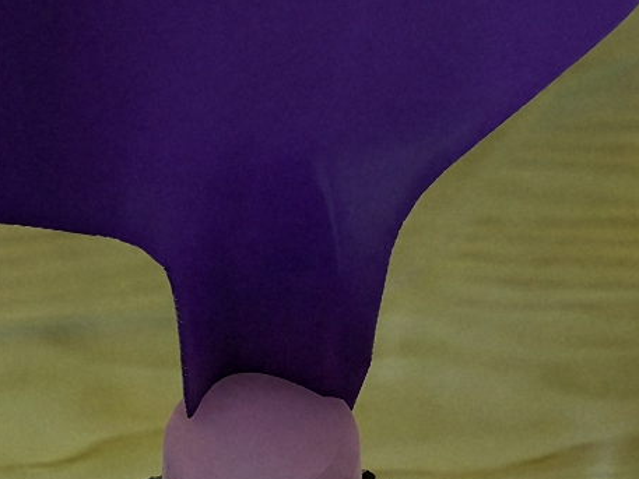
### Find the depth of the surface at (537, 115). Answer in mm. Number only.
219

### Find the depth of the surface at (401, 428). Answer in mm. Number only.
271

### Find the depth of the surface at (133, 158). Answer in mm. Number only.
62

### Find the depth of the surface at (16, 296). Answer in mm. Number only.
233

